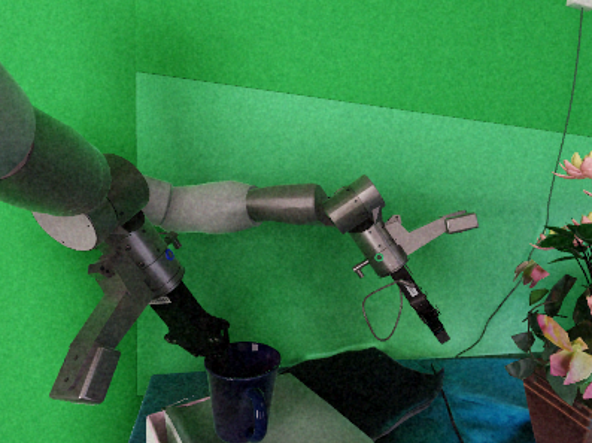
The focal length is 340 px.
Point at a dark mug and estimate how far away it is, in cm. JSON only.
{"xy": [254, 364], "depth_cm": 49.2}
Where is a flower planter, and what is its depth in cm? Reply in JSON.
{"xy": [568, 398], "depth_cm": 48.1}
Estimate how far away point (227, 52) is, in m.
0.69
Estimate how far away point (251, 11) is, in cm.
68.9
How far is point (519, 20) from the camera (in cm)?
84.0
